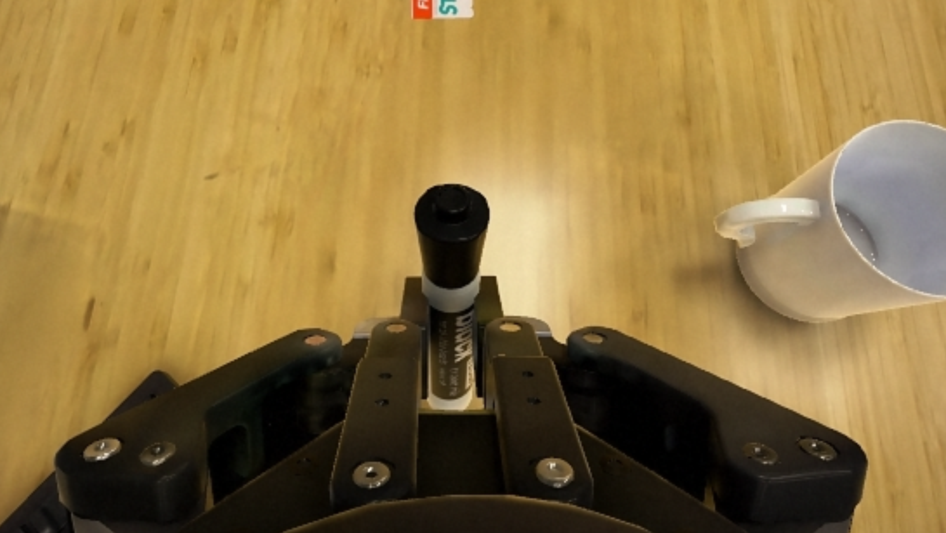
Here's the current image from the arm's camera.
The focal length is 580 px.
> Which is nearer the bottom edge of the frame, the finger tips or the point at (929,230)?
the finger tips
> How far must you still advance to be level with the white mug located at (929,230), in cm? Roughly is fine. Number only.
8
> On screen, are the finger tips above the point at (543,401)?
yes
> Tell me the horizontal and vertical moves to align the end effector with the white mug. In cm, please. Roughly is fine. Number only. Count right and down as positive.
+22, +0
